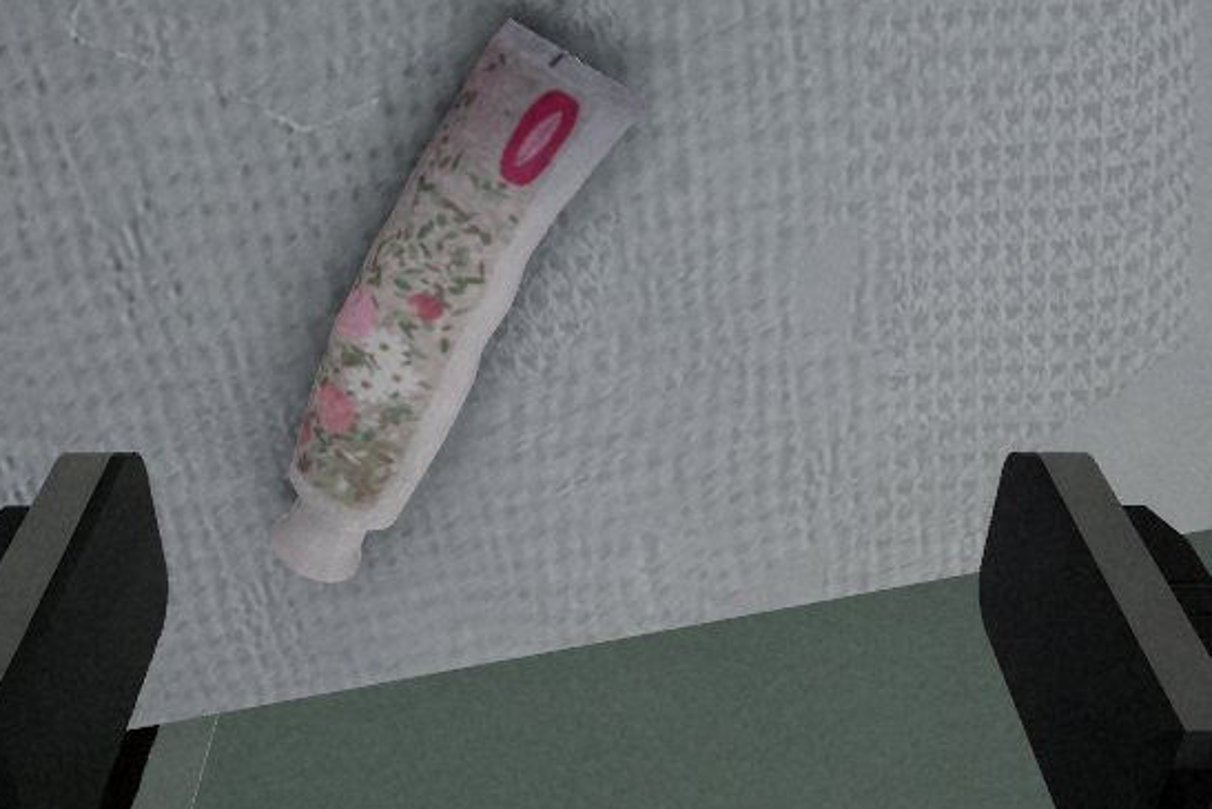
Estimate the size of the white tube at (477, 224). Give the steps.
Physical span ≈ 16.1 cm
Endpoints: (303, 505), (579, 60)
Span in the image = √((579 − 303)² + (505 − 60)²) = 524 px
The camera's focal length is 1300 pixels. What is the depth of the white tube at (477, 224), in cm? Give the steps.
Depth = focal length × physical span / span in the image = 1300 × 16.1 / 524 = 39.9 cm
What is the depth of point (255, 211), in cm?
38.7
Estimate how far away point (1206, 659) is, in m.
0.101
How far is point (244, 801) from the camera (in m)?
1.435
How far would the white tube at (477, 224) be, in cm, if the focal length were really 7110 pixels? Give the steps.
Depth = focal length × physical span / span in the image = 7110 × 16.1 / 524 = 218.5 cm
